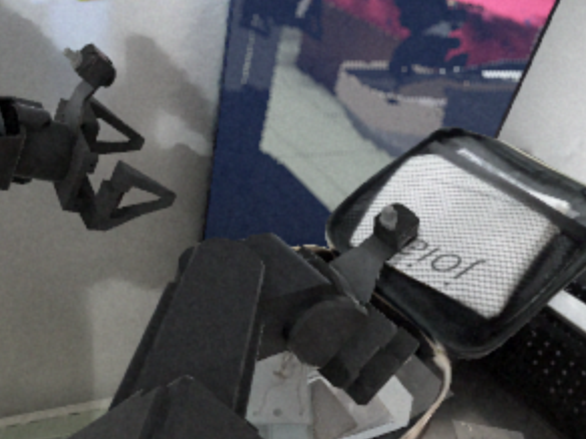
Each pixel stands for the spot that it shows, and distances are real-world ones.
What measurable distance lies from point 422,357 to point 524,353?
0.096m

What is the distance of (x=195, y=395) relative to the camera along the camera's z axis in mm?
197

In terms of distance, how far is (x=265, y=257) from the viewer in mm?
374

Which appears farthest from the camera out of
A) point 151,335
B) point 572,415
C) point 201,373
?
point 572,415

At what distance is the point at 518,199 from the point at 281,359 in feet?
0.862

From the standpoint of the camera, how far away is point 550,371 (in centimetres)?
56.5

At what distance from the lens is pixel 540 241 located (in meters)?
0.543

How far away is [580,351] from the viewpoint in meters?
0.530

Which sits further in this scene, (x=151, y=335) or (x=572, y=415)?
(x=572, y=415)

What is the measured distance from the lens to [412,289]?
0.566 metres

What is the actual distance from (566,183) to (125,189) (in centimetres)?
41.9

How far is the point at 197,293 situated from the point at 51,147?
0.918ft

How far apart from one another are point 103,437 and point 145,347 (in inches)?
2.69

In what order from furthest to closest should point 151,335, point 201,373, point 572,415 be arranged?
point 572,415, point 151,335, point 201,373

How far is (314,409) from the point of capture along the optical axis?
52.3 centimetres

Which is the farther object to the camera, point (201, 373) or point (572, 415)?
point (572, 415)

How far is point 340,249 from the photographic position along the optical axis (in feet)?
2.020

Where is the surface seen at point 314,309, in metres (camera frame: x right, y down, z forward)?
(0.012, 0.056, 0.366)

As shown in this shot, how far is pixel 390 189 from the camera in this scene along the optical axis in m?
0.619

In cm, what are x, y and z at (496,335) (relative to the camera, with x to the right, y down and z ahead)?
(17.7, 10.3, 53.5)

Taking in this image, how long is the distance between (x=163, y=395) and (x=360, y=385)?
0.920ft

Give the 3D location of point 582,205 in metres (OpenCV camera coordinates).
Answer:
(0.267, -0.011, 0.582)
